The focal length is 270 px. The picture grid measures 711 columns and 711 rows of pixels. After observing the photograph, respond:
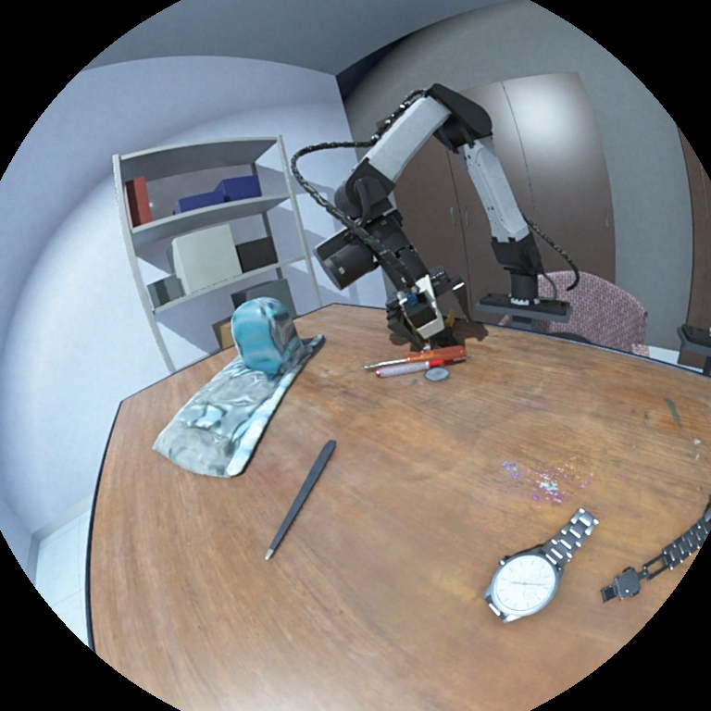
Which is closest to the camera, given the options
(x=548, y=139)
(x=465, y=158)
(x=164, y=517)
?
(x=164, y=517)

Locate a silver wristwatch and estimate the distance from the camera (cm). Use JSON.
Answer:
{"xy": [526, 575], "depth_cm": 10.1}

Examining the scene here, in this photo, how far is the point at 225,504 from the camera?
0.226 metres

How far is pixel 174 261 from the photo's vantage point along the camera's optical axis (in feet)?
3.943

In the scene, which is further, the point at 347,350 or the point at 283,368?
the point at 347,350

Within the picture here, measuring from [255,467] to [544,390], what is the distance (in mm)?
352

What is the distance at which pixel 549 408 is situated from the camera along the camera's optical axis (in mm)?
246

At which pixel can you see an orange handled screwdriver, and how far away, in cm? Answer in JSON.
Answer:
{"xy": [455, 355], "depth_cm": 38.6}

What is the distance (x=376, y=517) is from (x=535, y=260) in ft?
1.620

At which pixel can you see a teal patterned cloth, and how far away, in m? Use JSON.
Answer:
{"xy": [219, 406], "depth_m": 0.374}

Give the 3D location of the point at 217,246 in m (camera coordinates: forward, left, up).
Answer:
(1.253, 0.741, 0.583)

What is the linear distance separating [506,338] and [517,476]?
29.3 cm

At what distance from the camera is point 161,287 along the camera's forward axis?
113.4 centimetres

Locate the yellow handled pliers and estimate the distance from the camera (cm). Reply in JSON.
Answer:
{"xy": [444, 334], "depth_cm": 43.6}

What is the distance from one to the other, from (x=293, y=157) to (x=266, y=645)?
45.1cm

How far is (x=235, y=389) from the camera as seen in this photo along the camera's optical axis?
1.373 feet

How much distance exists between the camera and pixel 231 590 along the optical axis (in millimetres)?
139

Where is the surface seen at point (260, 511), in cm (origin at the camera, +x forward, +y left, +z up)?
(21.5, 8.8, -14.5)

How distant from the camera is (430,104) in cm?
28.0

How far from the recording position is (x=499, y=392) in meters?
0.300

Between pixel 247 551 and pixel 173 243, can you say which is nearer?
pixel 247 551
